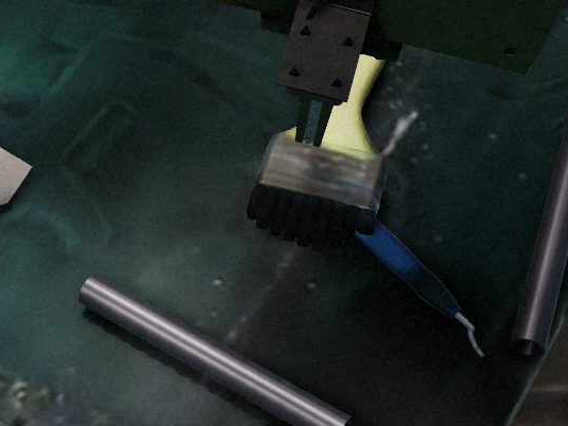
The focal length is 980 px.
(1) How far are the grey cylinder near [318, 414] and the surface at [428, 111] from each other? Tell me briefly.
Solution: About 193 mm.
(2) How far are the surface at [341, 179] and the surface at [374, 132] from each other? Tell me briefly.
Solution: About 60 mm.
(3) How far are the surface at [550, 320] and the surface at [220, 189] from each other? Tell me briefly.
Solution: About 177 mm.
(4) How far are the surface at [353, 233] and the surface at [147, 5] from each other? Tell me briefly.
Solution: About 215 mm.
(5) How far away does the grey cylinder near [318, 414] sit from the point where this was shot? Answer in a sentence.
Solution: That's 419 mm.
